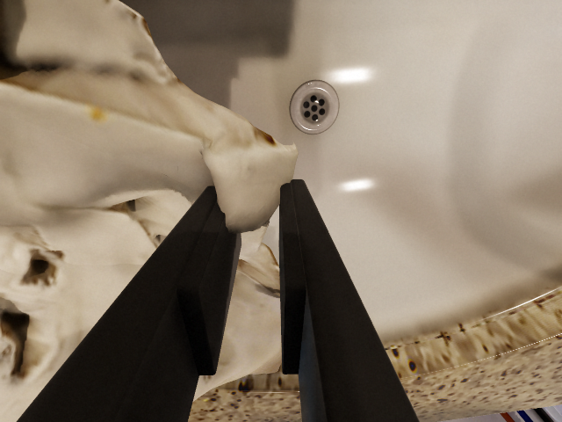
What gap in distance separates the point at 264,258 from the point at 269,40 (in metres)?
0.191

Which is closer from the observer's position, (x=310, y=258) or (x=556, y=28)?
(x=310, y=258)

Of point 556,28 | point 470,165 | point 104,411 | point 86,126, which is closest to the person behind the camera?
point 104,411

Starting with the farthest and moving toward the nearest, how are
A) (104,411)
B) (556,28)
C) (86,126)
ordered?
(556,28)
(86,126)
(104,411)

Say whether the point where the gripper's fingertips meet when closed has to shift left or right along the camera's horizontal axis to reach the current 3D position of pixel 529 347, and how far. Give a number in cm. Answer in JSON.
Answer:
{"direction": "right", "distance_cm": 17.6}

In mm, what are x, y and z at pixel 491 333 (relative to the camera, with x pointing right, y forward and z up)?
(156, 177, -91)

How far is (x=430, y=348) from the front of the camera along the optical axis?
184 mm

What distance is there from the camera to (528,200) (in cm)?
20.1

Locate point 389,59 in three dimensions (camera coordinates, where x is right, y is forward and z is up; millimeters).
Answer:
(99, 218, 138)

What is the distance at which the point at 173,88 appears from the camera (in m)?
0.070

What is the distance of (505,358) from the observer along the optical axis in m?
0.167

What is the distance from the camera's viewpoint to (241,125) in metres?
0.062

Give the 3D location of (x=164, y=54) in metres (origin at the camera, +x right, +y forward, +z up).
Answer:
(-0.089, 0.182, 0.119)

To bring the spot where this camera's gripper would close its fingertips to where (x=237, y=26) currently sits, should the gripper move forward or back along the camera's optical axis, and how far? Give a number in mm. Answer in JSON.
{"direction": "forward", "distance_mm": 116}

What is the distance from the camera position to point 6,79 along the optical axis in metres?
0.070

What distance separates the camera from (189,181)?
0.209ft

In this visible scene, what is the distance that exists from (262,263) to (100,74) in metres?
0.089

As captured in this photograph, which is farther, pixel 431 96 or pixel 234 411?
pixel 431 96

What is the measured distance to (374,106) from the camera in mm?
241

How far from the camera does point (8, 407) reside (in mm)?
85

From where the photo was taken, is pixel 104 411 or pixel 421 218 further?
pixel 421 218

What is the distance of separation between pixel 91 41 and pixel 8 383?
0.393 feet

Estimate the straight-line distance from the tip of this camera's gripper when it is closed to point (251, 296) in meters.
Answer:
0.055

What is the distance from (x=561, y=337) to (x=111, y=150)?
27.0 centimetres

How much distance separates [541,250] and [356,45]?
0.741 feet

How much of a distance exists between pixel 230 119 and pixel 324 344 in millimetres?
55

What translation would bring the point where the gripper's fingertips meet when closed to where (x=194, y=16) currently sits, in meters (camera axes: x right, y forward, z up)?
(-0.056, 0.100, 0.143)
